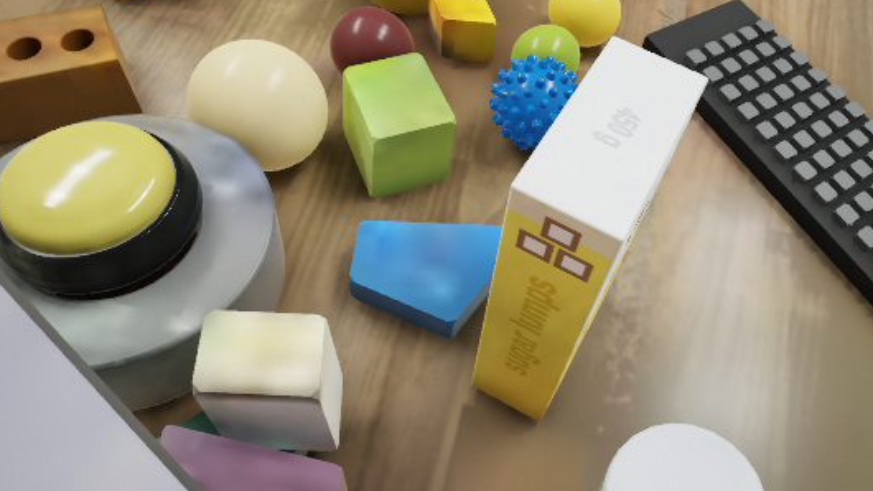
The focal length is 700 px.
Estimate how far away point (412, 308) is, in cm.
35.7
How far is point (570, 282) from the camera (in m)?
0.246
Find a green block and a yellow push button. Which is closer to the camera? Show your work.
Green block: pixel (391, 102), depth: about 38.8 cm
Yellow push button: pixel (106, 211), depth: about 29.0 cm
Comparison: 29.0 < 38.8
Closer to the camera: yellow push button
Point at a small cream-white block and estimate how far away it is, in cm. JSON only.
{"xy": [287, 378], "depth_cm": 27.2}
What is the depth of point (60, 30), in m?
0.398
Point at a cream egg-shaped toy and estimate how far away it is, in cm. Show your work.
Position in the image: (234, 88)
Endpoints: (233, 139), (294, 52)
Apparent size = sqrt((294 - 233)^2 + (139 - 52)^2) = 106 px
Actual size: about 5.8 cm
Distance = focal length * actual size / apparent size = 700 * 5.8 / 106 = 38.3 cm
